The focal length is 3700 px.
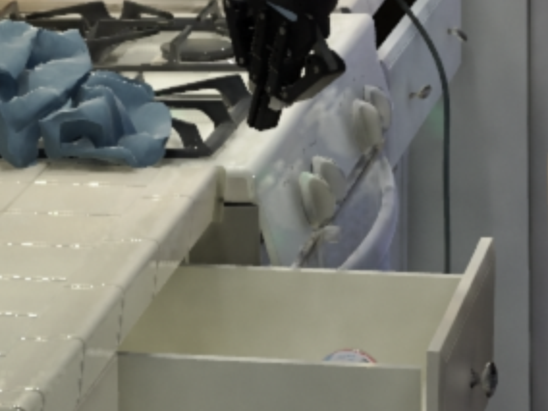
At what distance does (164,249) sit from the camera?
313.6 cm

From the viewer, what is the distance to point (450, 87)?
486.4 cm

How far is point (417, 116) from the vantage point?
4.388 m

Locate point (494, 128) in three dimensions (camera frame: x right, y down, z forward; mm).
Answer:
(290, -101, 4867)

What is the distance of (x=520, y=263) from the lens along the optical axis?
16.088 ft

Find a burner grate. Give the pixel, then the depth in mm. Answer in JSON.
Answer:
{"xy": [193, 147], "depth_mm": 3427}

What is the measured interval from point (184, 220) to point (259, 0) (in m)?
0.294

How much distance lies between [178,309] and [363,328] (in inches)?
6.70

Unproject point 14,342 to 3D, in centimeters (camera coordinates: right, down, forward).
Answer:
(-19.7, 10.4, 280.5)

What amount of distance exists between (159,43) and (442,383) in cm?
114.0

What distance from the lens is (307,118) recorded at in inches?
144.12

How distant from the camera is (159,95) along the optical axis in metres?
3.590

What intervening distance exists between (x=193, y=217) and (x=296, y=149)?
33.6 cm

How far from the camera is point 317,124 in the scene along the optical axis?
3.707m

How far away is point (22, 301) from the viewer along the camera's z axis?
2918 mm
